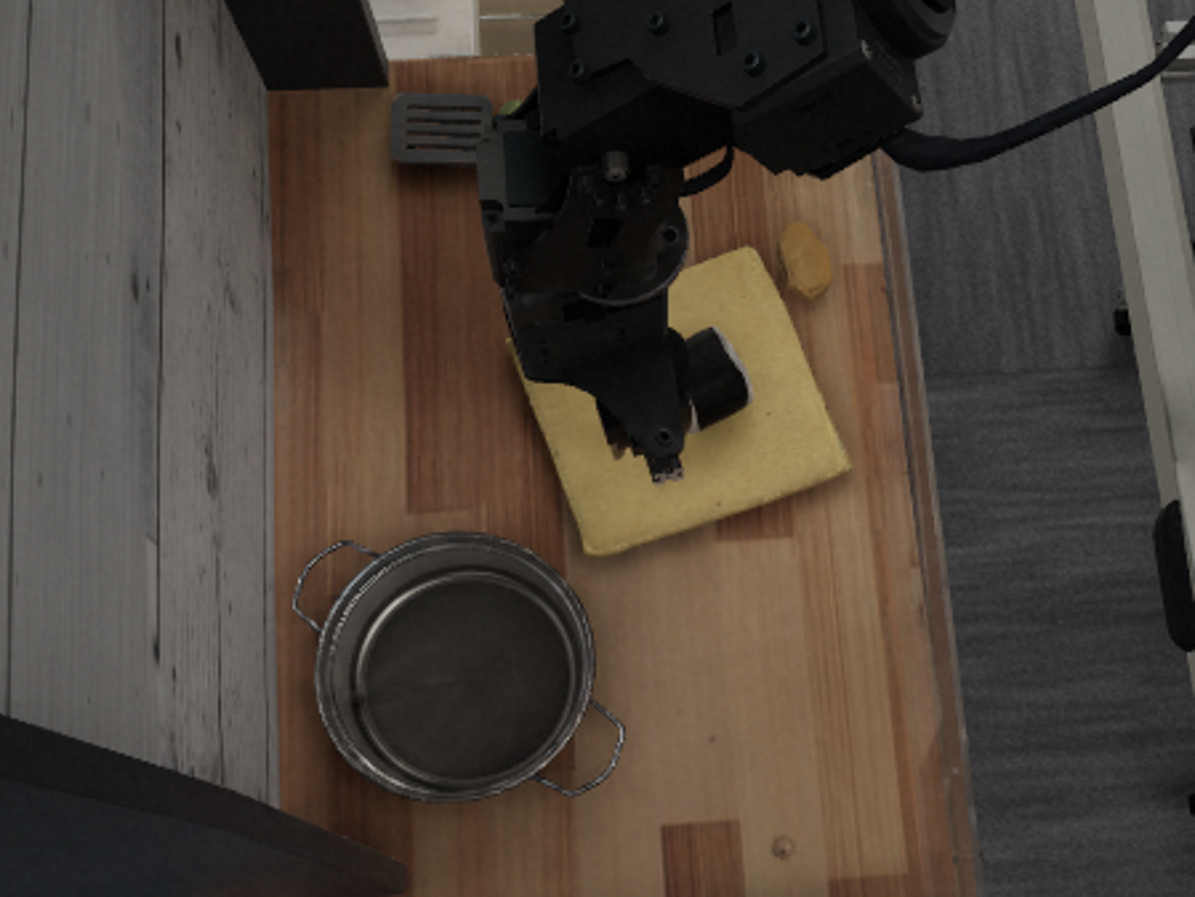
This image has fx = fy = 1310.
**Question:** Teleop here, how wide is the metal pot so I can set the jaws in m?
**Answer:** About 0.101 metres across.

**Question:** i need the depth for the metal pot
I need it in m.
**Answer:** I'd estimate 0.501 metres.

